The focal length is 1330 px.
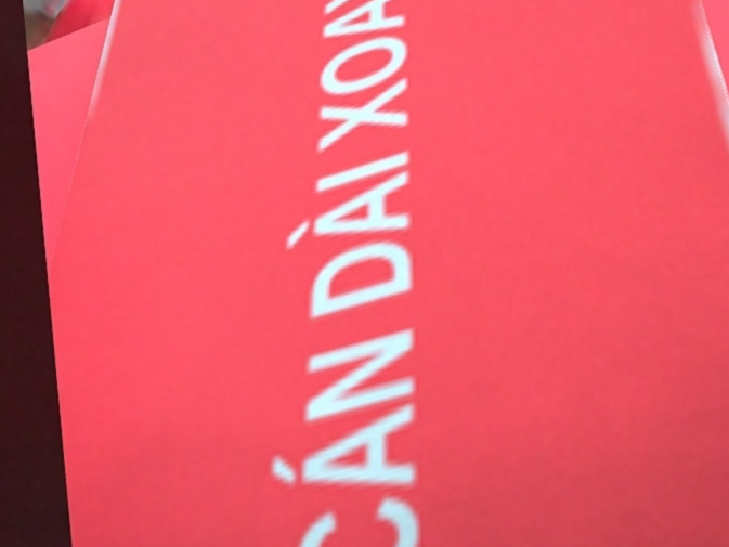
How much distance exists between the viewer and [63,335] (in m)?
0.149

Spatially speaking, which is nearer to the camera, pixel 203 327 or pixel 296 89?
pixel 203 327

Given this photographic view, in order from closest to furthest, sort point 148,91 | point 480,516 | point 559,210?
point 480,516 < point 559,210 < point 148,91

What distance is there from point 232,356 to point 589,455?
4.2cm

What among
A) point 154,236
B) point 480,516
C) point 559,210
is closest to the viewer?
point 480,516

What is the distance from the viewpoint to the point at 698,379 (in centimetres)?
11.0

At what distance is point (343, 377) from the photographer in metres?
0.127

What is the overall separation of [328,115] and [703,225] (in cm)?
5.2

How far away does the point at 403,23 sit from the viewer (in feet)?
0.540

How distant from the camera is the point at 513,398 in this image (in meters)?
0.117

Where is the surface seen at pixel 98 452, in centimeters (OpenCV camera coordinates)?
(-2.7, 1.8, 13.4)

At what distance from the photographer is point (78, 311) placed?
15.1cm

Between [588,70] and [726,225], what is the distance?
3.0 cm

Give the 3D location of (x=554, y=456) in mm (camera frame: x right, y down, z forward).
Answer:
(16, 15, 111)

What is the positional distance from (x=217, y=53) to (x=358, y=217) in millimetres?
46

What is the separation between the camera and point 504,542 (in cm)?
10.7

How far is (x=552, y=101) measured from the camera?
0.143 m

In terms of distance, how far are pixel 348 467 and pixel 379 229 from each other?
0.030m

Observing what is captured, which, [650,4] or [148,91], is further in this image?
[148,91]

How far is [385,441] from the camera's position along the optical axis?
0.120 meters

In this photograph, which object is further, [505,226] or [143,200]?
[143,200]

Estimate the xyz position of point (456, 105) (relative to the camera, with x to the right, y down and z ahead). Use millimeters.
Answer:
(10, -19, 149)
